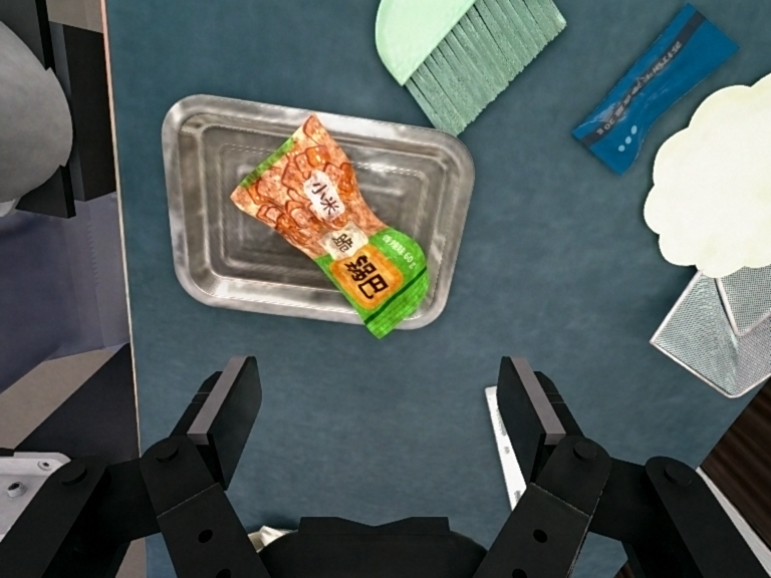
- Tell me the along-axis distance from the gripper's tips to the blue snack packet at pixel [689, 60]. I need it in cm. Round it. Answer in a sentence.
- Ignoring sideways offset, the blue snack packet is ahead of the fingertips along the tool axis by 23 centimetres.
- Tell me the along-axis distance from the gripper's tips to the light green hand brush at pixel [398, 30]. I need it in cm. Round it. Answer in a sentence.
- Ignoring sideways offset, the light green hand brush is ahead of the fingertips along the tool axis by 23 centimetres.
- Tell me the along-axis distance from the gripper's tips to the spot at pixel [416, 78]. I need it in cm. Round it. Answer in a sentence.
- Ignoring sideways offset, the spot at pixel [416, 78] is ahead of the fingertips along the tool axis by 23 centimetres.
- Tell me the along-axis distance from the gripper's tips to the spot at pixel [252, 236]. I need it in cm. Round it. Answer in a sentence.
- Ignoring sideways offset, the spot at pixel [252, 236] is ahead of the fingertips along the tool axis by 24 centimetres.
